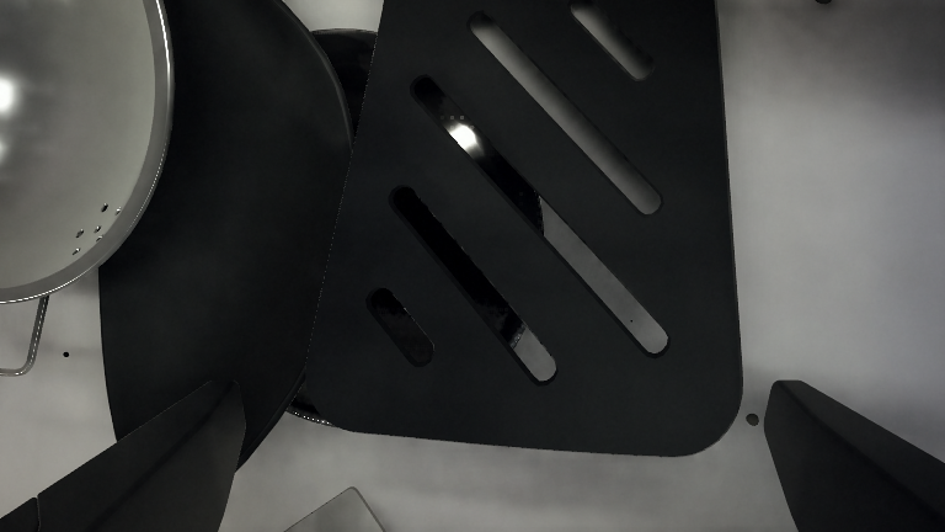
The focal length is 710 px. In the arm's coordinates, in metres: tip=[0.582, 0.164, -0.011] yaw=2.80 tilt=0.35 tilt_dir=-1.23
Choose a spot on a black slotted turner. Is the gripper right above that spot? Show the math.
Black slotted turner: at (681, 256)
Going straight down, the gripper lands at: (510, 395)
Offset right in the picture: about 0.029 m
Offset up in the picture: about 0.024 m
Picture right, in the arm's axes = (cos(yaw), sin(yaw)) = (cos(2.80), sin(2.80)) = (-0.942, 0.335)
Picture up, in the arm's axes = (-sin(yaw), cos(yaw)) = (-0.335, -0.942)
Move = offset right * picture right + offset up * picture up = 0.029 * (-0.942, 0.335) + 0.024 * (-0.335, -0.942) = (-0.035, -0.013) m
New position = tip + move = (0.582, 0.164) + (-0.035, -0.013) = (0.547, 0.151) m
Distance to move = sqrt((-0.035)^2 + (-0.013)^2) = 0.037 m
Lined up (within 0.02 m)? 0.037 >= 0.02, so no
